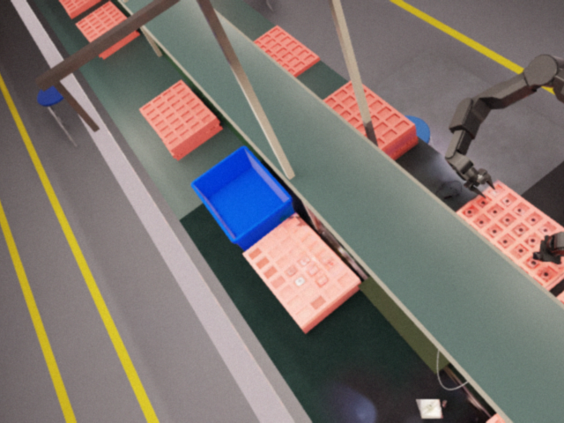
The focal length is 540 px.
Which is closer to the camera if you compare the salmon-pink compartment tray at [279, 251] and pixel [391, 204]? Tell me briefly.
Pretty sure it's pixel [391, 204].
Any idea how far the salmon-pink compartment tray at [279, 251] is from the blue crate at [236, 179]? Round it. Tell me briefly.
Roughly 0.6 metres.
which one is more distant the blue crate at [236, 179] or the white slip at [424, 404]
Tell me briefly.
The blue crate is the more distant one.
